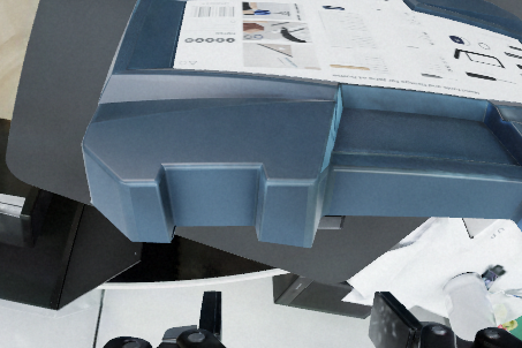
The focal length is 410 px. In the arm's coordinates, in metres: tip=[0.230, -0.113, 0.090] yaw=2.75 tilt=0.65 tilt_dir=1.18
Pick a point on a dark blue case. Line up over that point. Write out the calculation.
Dark blue case: pixel (403, 96)
Where the gripper would land: (288, 230)
Error right in the image ~ 0.072 m
Error up in the image ~ 0.035 m
Image right, in the arm's axes = (cos(yaw), sin(yaw)) = (cos(2.75), sin(2.75)) = (-0.924, 0.382)
Image up, in the arm's axes = (-sin(yaw), cos(yaw)) = (-0.382, -0.924)
Move = error right * image right + error up * image up = 0.072 * (-0.924, 0.382) + 0.035 * (-0.382, -0.924) = (-0.080, -0.005) m
Goal = tip + move = (0.230, -0.113) + (-0.080, -0.005) = (0.150, -0.118) m
Length of the move = sqrt((-0.080)**2 + (-0.005)**2) = 0.080 m
Already lined up (within 0.02 m)? 0.080 >= 0.02, so no
